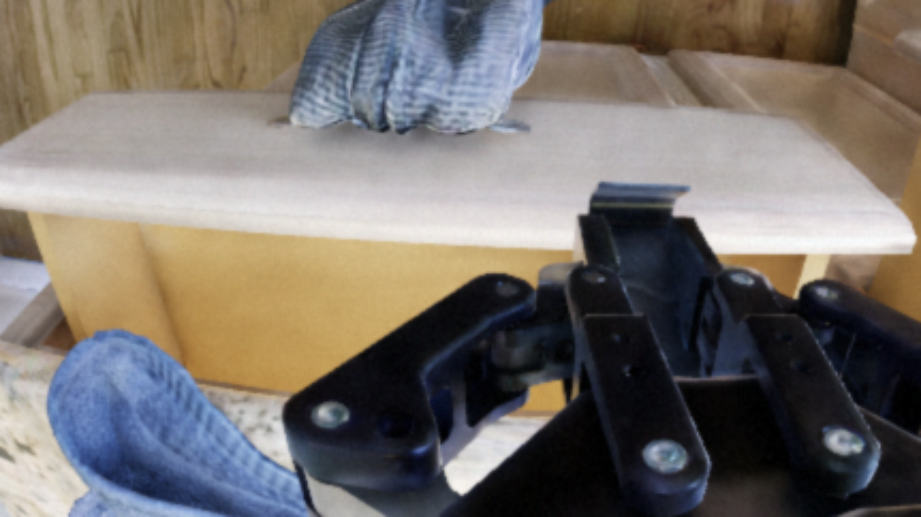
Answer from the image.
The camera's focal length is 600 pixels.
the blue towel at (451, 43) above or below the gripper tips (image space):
above
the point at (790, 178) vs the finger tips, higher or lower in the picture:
higher
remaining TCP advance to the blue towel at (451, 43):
0.122 m
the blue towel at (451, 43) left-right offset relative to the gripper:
left by 0.067 m
